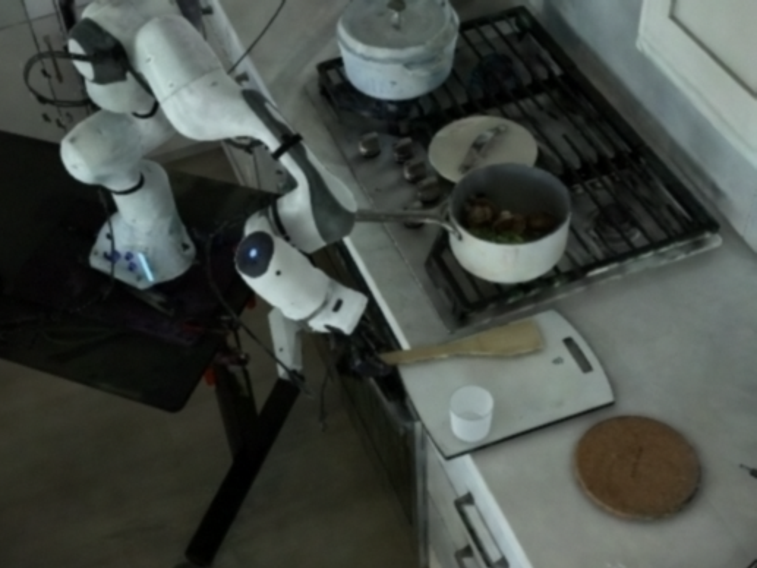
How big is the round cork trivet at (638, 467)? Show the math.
Real span ≈ 18.4 cm
Endpoints: (574, 467), (700, 467)
Span in the image = 700 - 574 = 126 px
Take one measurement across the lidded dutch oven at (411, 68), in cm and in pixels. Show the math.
Real span ≈ 21.3 cm
Endpoints: (345, 72), (452, 66)
Span in the image = √((452 - 345)² + (72 - 66)²) = 107 px
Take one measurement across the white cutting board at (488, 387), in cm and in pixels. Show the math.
Real span ≈ 31.2 cm
Endpoints: (415, 412), (594, 352)
Span in the image = √((594 - 415)² + (412 - 352)²) = 189 px
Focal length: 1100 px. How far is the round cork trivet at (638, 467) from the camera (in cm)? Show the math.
Depth = focal length × real span / span in the image = 1100 × 18.4 / 126 = 160.6 cm
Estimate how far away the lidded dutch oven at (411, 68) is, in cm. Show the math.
Depth = focal length × real span / span in the image = 1100 × 21.3 / 107 = 219.0 cm
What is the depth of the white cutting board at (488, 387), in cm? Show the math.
Depth = focal length × real span / span in the image = 1100 × 31.2 / 189 = 181.6 cm
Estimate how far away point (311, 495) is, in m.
2.80
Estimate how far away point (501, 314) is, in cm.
187.1
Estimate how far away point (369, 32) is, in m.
2.17
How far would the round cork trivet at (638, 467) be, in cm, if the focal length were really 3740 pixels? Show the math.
Depth = focal length × real span / span in the image = 3740 × 18.4 / 126 = 546.2 cm
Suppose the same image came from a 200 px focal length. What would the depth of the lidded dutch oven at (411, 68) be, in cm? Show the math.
Depth = focal length × real span / span in the image = 200 × 21.3 / 107 = 39.8 cm
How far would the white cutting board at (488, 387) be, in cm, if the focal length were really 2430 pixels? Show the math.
Depth = focal length × real span / span in the image = 2430 × 31.2 / 189 = 401.1 cm
